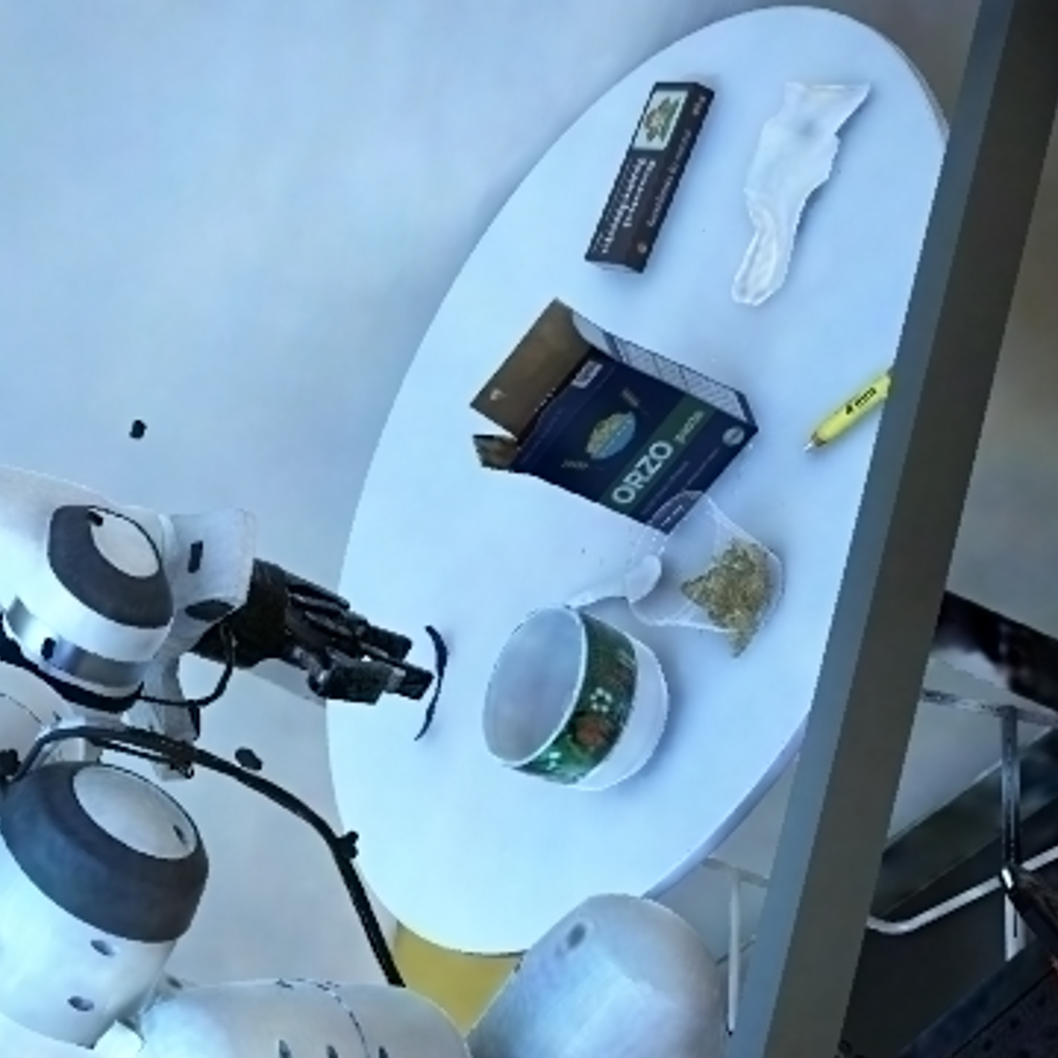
which one closer to camera, the clear cup or the dark printed bar package?
=> the clear cup
Is the clear cup's width bigger than 0.08 m?
=> yes
Determine the length of the dark printed bar package.
=> approximately 0.16 m
